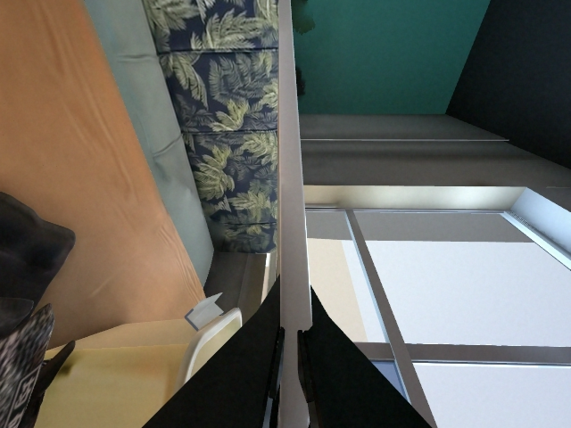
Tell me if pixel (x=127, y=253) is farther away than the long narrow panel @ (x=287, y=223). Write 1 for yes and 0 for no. 1
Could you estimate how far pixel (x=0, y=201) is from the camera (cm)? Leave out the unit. 15.4
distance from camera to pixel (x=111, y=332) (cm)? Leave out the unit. 24.9
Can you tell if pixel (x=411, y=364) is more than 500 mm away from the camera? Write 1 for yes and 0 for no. 1
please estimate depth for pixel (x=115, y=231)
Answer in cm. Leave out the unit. 27.9
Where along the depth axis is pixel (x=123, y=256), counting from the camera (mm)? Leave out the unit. 293
